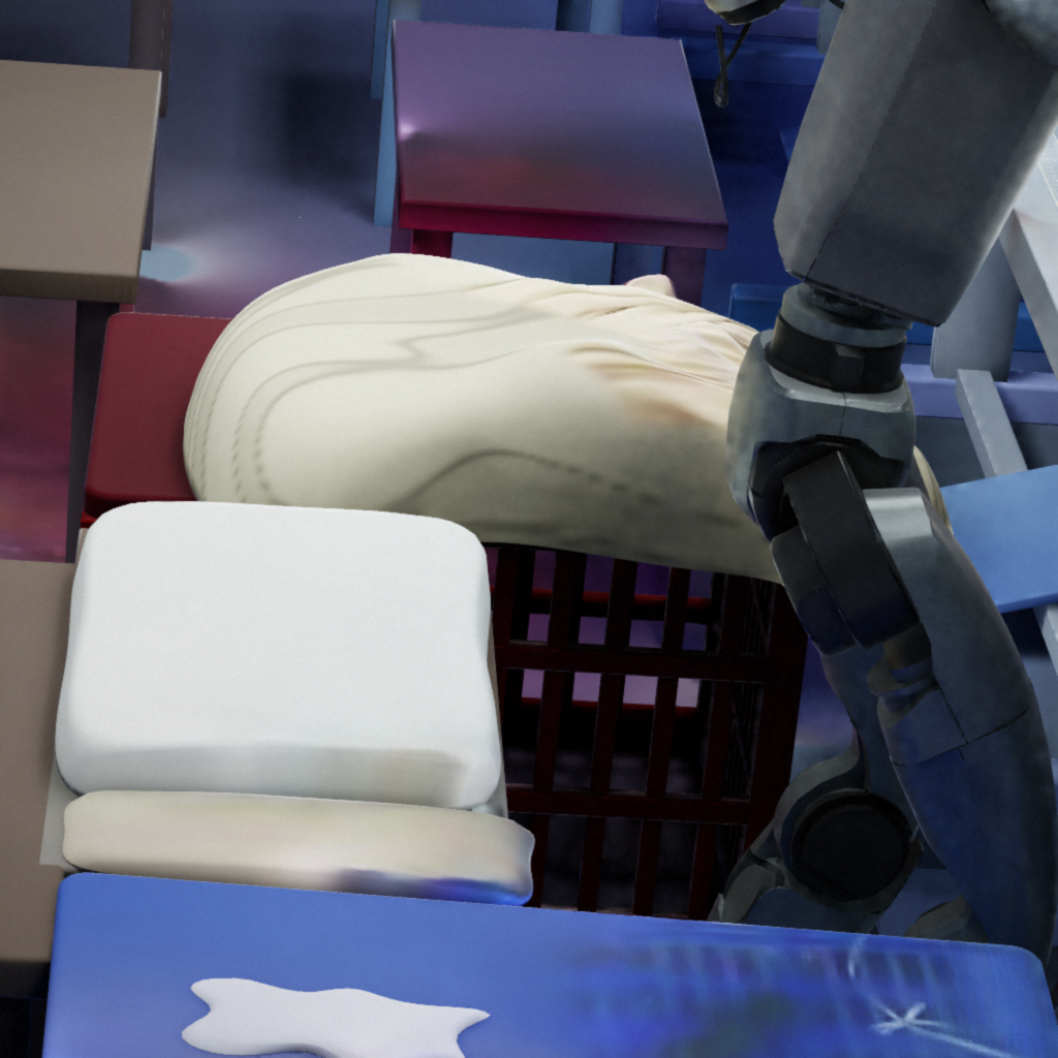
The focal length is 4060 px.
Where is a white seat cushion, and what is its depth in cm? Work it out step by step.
Location: (161, 689)
Edge pixels: (68, 646), (486, 661)
Span in the image = sqrt((486 - 68)**2 + (661 - 646)**2) = 418 px
Physical span ~ 29.3 cm
Distance = focal length * physical span / span in the image = 4060 * 29.3 / 418 = 284.6 cm
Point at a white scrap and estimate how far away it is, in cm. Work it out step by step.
Location: (228, 1031)
Edge pixels: (205, 1016), (478, 1022)
Span in the image = sqrt((478 - 205)**2 + (1022 - 1016)**2) = 273 px
Physical span ~ 16.7 cm
Distance = focal length * physical span / span in the image = 4060 * 16.7 / 273 = 248.4 cm
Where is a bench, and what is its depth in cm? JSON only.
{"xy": [54, 838], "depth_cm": 266.6}
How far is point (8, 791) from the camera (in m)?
2.719
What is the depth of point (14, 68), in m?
4.108
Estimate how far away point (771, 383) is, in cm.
267.2
